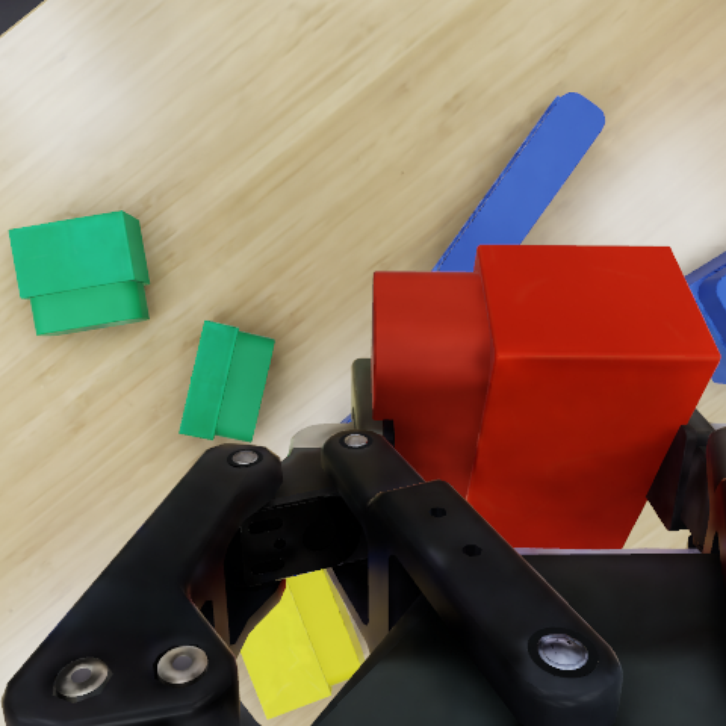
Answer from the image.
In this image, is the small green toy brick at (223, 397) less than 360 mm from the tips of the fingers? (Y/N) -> Y
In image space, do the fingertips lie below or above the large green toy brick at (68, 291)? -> below
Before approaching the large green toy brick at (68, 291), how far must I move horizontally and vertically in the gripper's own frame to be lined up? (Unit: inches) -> left 7.5 in, down 1.6 in
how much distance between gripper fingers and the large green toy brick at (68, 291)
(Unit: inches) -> 11.7 in
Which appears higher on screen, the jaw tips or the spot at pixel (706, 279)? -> the spot at pixel (706, 279)
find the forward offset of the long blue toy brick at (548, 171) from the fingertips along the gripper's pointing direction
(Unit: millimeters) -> 238 mm
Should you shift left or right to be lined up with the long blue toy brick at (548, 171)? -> right
